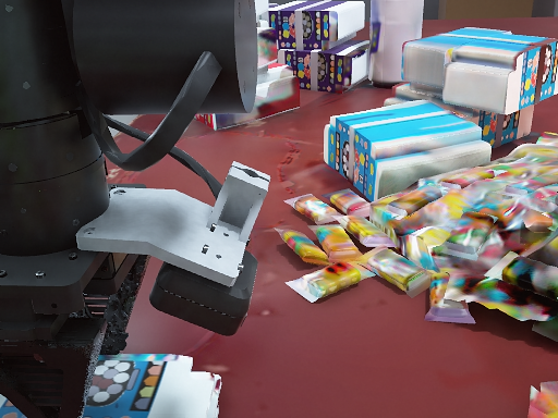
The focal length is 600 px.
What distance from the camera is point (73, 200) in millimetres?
252

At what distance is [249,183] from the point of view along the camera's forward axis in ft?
0.89

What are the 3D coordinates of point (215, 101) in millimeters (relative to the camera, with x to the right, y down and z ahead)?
(-24, -40, 223)

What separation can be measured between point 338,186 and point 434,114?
12.4cm

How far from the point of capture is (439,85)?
2.139ft

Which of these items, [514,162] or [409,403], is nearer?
[409,403]

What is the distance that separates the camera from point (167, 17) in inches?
8.17

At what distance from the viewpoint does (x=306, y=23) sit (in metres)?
0.93

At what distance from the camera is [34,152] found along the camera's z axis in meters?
0.24

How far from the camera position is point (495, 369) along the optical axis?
0.35 m

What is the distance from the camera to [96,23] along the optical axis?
0.21m

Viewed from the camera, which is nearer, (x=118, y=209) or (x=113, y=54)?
(x=113, y=54)

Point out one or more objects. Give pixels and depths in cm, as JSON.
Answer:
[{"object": "candy packet", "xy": [518, 274], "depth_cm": 39.3}]

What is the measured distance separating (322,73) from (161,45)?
2.471ft

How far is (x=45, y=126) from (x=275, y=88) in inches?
23.76

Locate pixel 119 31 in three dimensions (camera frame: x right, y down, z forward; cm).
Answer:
(-5.6, -6.2, 21.0)

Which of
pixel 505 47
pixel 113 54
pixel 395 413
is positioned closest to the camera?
pixel 113 54

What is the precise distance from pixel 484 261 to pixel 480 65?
0.875 feet
